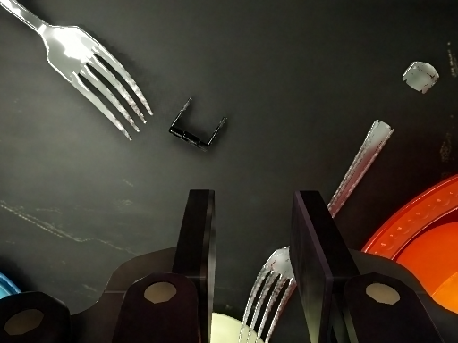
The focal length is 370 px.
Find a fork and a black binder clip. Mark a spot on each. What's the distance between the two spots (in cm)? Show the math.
Fork: pixel (62, 54), depth ≈ 18.6 cm
Black binder clip: pixel (195, 142), depth ≈ 19.6 cm
Difference across the image ≈ 7.9 cm
Depth difference = 19.6 − 18.6 = 1.0 cm
Distance = √(difference across the image² + depth difference²) = √(7.9² + 1.0²) = 8.0 cm
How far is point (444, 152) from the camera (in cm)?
21.3
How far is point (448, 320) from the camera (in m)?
0.06
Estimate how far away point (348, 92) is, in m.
0.20
